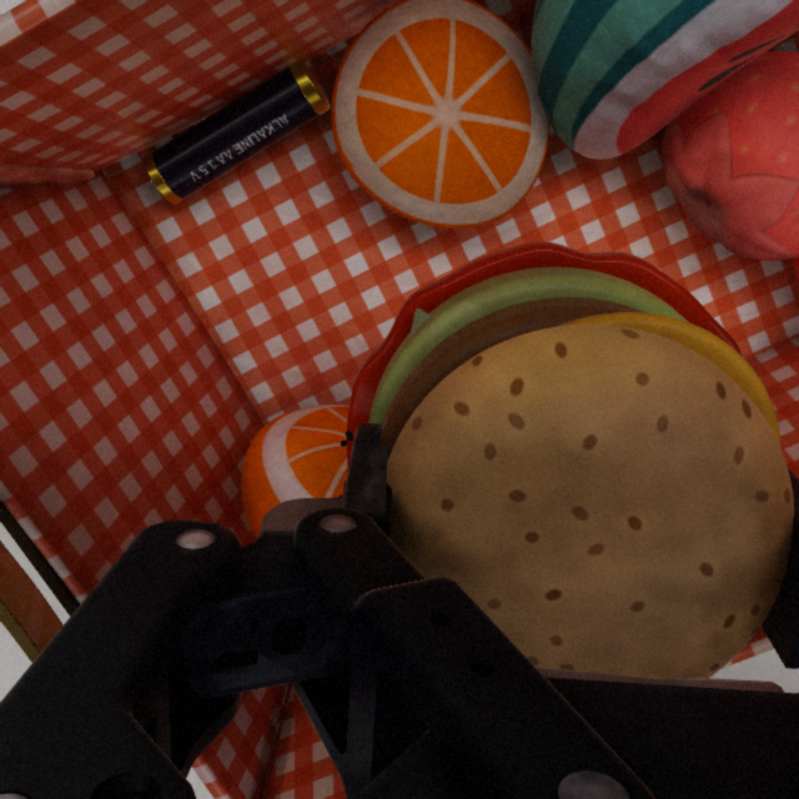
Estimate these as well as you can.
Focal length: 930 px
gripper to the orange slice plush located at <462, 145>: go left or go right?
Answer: left
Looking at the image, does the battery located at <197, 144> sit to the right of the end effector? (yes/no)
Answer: no
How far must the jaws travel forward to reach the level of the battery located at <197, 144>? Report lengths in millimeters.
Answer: 85 mm
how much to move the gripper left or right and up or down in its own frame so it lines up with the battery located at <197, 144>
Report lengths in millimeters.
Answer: left 82 mm; up 51 mm
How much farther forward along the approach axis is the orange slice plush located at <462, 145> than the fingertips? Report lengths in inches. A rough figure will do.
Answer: 2 in
